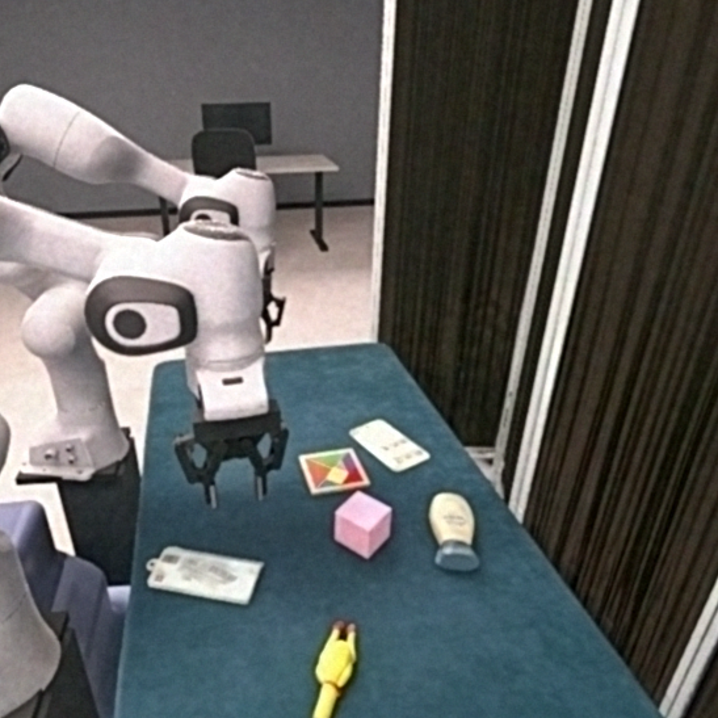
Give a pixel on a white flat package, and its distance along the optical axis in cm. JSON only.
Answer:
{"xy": [208, 574], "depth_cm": 92.2}

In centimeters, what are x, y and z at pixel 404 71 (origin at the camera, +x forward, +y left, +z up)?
(160.2, -11.8, 82.5)

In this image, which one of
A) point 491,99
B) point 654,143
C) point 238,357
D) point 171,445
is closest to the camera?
point 238,357

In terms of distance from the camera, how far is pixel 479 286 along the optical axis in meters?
1.931

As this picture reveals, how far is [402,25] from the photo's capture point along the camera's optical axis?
5.073 ft

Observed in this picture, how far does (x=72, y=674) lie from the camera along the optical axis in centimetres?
81.9

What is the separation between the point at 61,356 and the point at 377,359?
2.987 feet

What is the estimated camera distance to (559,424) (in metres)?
1.478

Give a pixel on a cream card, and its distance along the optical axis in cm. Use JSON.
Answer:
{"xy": [395, 452], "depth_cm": 125.9}

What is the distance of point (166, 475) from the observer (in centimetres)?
114.4

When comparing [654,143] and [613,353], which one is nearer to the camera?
[654,143]

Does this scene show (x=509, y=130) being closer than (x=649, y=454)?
No

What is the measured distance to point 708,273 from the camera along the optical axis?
1063 mm

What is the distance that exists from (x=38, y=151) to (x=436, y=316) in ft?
4.513

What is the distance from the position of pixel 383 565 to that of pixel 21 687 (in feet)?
1.851

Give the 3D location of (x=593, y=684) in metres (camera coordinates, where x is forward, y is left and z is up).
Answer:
(0.827, -0.313, -0.445)

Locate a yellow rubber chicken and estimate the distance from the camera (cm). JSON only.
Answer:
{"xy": [336, 668], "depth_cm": 77.7}

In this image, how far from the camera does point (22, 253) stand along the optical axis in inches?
22.18

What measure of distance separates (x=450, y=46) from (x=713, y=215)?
0.904m

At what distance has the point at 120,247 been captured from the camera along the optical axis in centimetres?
58.8
